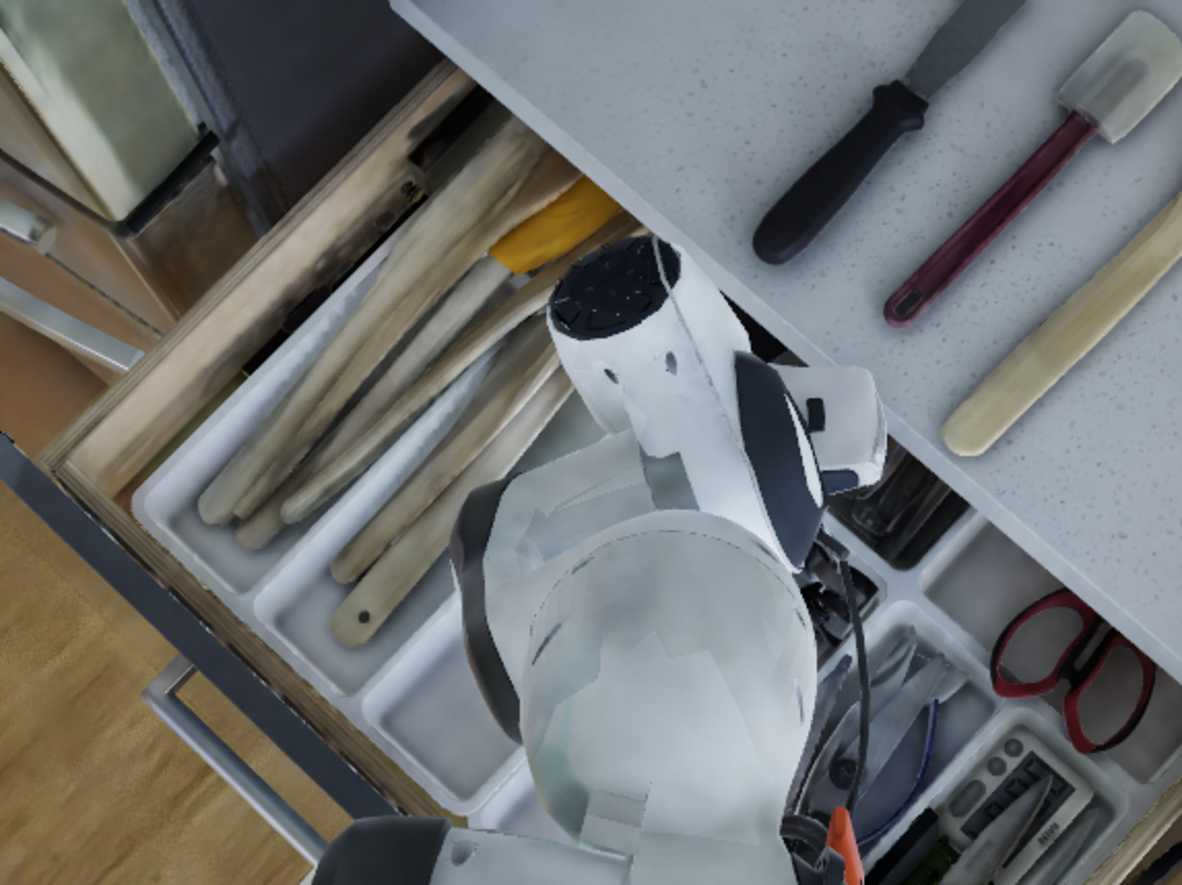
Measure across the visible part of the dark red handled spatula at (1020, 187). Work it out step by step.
Actual size ≈ 23.8 cm
Opposite edges: (889, 325), (1170, 31)
Size in pixels = √((1170 − 889)² + (325 − 31)²) = 407 px
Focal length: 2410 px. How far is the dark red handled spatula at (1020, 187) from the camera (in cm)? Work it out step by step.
Distance from the camera = focal length × actual size / size in pixels = 2410 × 23.8 / 407 = 140.9 cm
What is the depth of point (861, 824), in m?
1.421
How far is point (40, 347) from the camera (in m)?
2.322
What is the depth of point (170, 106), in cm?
136.1
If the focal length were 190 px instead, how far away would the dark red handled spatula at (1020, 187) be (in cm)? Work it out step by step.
Distance from the camera = focal length × actual size / size in pixels = 190 × 23.8 / 407 = 11.1 cm
